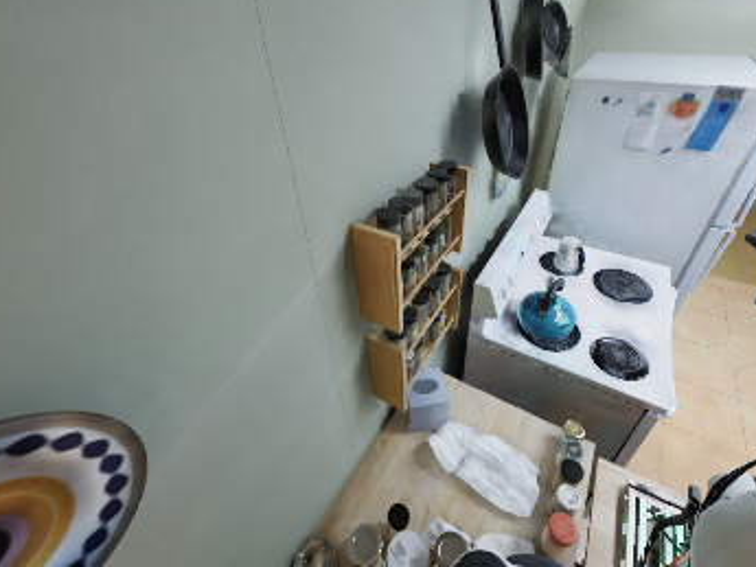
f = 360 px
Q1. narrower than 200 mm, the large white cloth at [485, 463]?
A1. Yes

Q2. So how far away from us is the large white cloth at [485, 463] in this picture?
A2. 941 mm

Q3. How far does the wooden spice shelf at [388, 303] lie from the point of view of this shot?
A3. 690 mm

